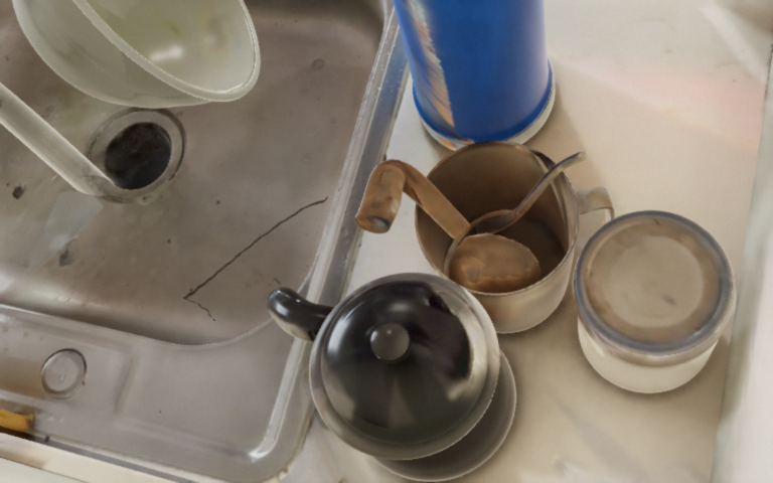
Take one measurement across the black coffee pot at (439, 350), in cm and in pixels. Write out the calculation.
True size ≈ 11.9 cm
Edge pixels: (316, 408), (491, 321)
Size in the image = √((491 - 316)² + (408 - 321)²) = 195 px
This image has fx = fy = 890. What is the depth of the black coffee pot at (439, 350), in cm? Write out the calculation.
Depth = focal length × true size / size in the image = 890 × 11.9 / 195 = 54.3 cm
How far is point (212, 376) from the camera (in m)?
0.71
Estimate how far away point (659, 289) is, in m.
0.55
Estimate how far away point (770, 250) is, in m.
0.53
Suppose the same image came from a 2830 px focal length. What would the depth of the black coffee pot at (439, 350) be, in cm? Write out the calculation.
Depth = focal length × true size / size in the image = 2830 × 11.9 / 195 = 172.7 cm
